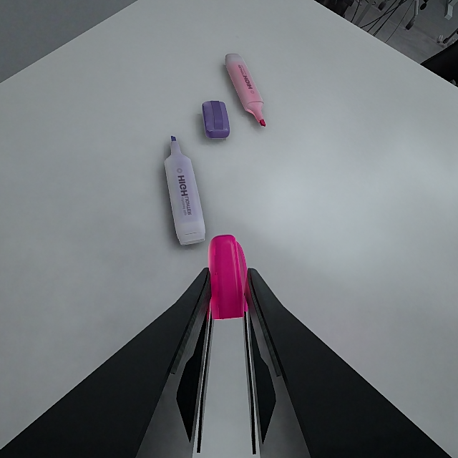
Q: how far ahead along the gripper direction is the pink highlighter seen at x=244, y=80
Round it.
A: 21 cm.
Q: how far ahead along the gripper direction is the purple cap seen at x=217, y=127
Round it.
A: 15 cm.
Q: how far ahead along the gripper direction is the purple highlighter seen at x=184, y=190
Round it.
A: 9 cm.
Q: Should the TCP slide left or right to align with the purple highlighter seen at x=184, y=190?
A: Left.
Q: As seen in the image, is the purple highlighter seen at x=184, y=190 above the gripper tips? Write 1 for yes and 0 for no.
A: 1.
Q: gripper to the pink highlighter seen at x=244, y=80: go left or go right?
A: Right.
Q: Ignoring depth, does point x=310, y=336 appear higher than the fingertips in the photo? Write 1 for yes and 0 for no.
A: 0.
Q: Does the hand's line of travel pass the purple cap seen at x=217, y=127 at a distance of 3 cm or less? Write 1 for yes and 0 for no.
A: 0
